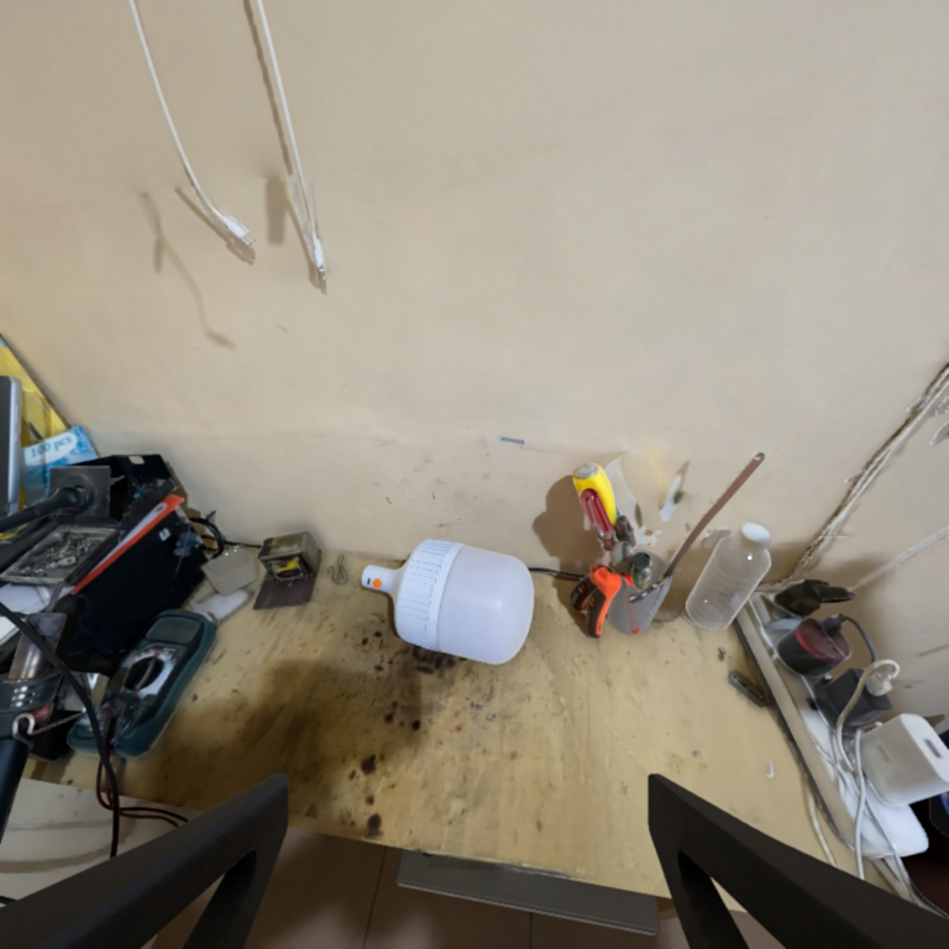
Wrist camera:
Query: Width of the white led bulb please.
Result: 12 cm
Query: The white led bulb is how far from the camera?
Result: 43 cm
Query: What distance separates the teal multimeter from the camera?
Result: 43 cm
